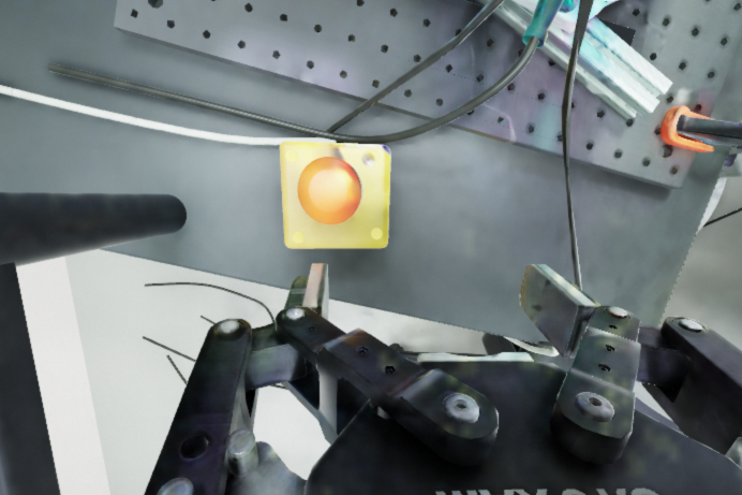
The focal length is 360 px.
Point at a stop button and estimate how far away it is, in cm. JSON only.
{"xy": [347, 209], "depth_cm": 20.8}
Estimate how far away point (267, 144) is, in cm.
27.7
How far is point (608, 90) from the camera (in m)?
0.272
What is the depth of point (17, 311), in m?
0.144
